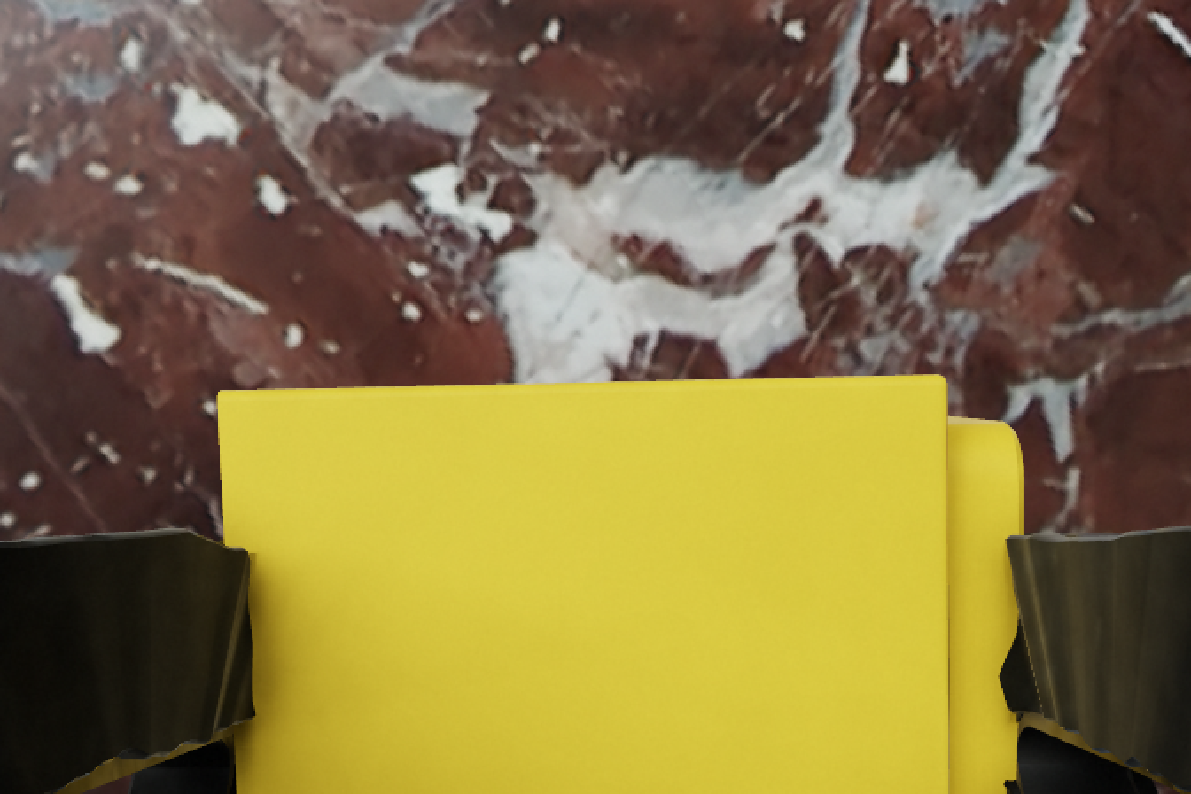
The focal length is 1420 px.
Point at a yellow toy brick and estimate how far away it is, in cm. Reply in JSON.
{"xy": [589, 780], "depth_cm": 7.6}
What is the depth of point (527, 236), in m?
0.176
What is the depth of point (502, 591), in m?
0.075
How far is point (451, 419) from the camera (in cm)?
7.4
